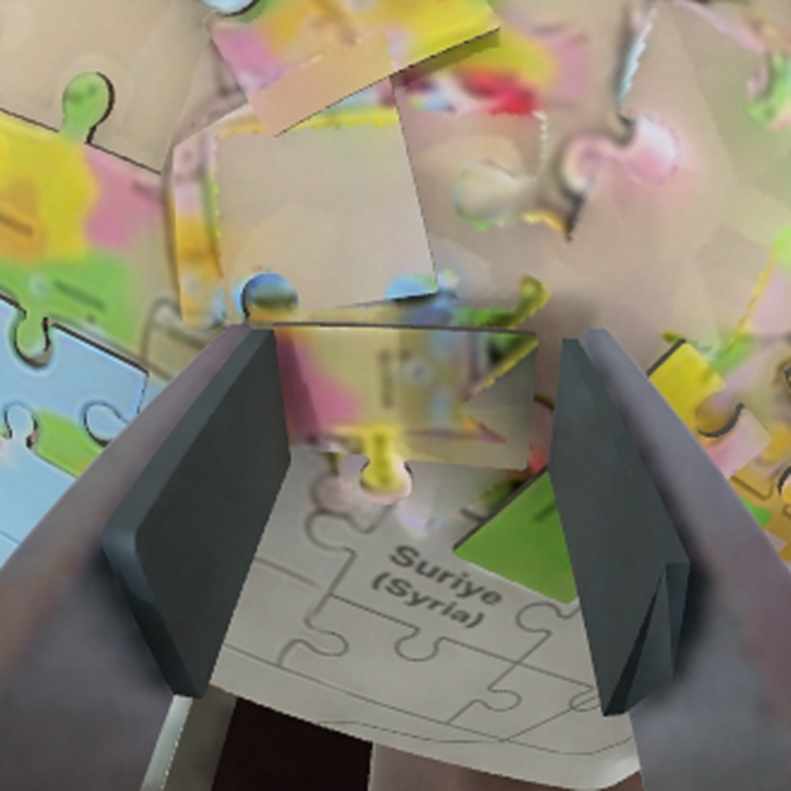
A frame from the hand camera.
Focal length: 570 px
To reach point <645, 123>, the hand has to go right.
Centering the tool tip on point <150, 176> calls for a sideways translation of 0.04 metres to the left.
